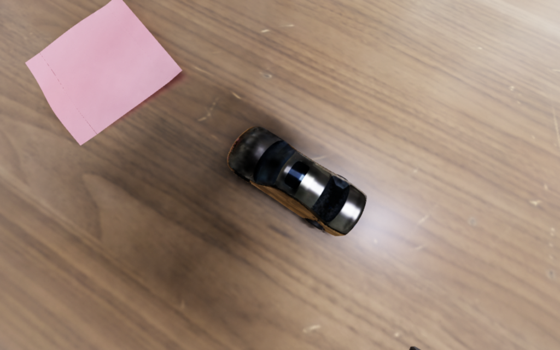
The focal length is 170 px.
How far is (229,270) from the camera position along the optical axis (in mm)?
89

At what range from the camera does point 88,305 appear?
86 millimetres

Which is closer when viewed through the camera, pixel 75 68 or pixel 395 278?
pixel 395 278

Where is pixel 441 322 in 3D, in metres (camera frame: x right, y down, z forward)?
(0.082, 0.075, 0.085)

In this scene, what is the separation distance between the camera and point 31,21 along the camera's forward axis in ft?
0.39

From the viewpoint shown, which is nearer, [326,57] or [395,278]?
[395,278]

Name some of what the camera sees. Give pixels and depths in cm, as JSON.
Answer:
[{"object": "black toy car", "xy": [286, 163], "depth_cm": 7.8}, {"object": "pink sticky note", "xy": [109, 71], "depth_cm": 10.9}]

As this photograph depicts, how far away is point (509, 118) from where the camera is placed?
10.6 centimetres

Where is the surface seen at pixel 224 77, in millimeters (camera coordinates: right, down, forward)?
(-36, -64, 110)

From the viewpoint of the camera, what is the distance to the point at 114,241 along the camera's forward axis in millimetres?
92

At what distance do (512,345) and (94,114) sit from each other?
0.858 ft

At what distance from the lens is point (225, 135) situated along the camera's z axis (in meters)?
0.10

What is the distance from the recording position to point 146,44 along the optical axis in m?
0.11

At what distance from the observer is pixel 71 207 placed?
95mm

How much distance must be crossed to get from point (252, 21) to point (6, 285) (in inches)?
8.25

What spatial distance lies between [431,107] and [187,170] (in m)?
0.16

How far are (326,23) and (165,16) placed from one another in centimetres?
11.4
